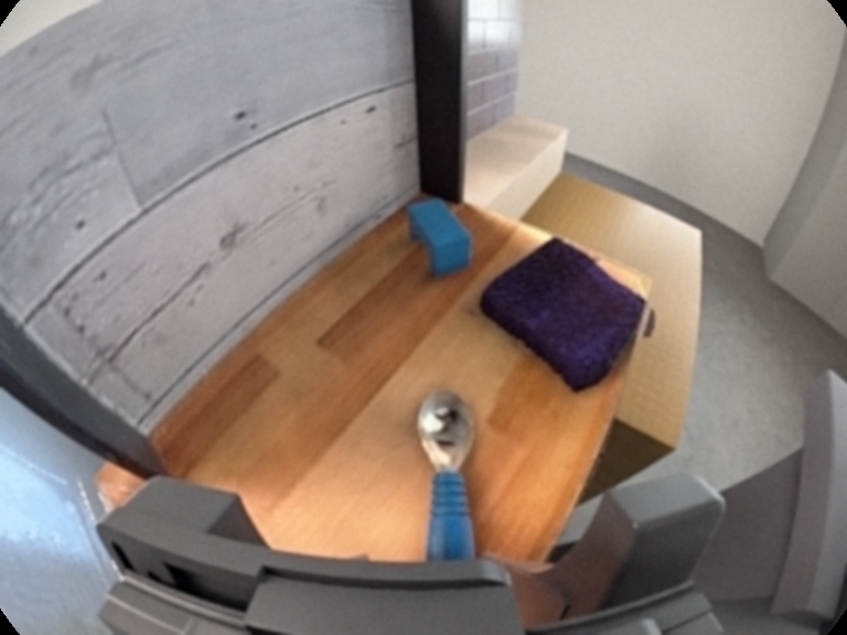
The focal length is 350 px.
**how far is the spoon located at (439, 431) off the gripper centerline, left or right?**
8 millimeters to the right

**How far is the folded purple cloth located at (571, 301) from the end effector fingertips?**
~193 millimeters

**Shift the hand to face the blue toy located at (442, 251): how much over and up or down?**
13 millimeters to the right / 130 millimeters up

**How far must the fingertips go to be at the surface at (441, 225)?**
~224 millimeters

**Work out how the tool tip must move in its own frame to touch the surface at (159, 282).**
153 millimeters to the left / 119 millimeters up / 56 millimeters forward

**Find the left/right offset of the surface at (307, 379) relative to the tips of the gripper.**
77 millimeters to the left

**How far ahead along the tool axis is the surface at (307, 379) from the TCP?**
~99 millimeters

